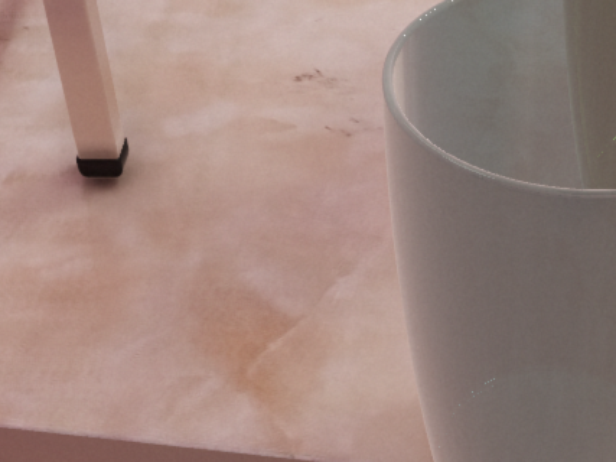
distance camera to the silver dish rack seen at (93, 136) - 46.6 cm
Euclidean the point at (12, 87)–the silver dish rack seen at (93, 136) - 6.8 cm
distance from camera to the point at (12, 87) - 52.1 cm
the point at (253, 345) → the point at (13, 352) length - 6.5 cm
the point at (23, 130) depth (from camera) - 50.1 cm
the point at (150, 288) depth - 43.8 cm
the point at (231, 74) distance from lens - 52.1 cm
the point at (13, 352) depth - 41.9 cm
